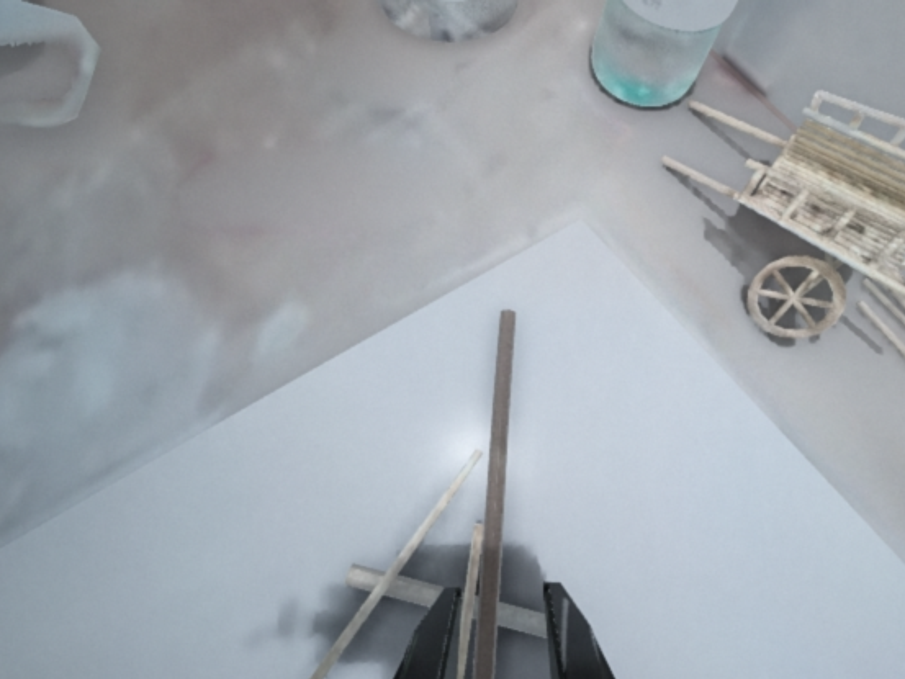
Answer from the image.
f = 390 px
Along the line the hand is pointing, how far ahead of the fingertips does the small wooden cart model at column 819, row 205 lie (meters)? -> 0.114m forward.
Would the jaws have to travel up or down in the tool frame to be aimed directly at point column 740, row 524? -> Go down.
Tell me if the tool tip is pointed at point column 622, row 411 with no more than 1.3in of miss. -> No.
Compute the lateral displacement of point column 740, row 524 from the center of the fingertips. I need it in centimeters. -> 9.6cm to the right, roughly.
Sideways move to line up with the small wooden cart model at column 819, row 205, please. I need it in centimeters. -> 14.4cm to the right or so.
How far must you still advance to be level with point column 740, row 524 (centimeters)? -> Approx. 4.6cm.
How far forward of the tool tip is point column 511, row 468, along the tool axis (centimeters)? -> 5.5cm or so.
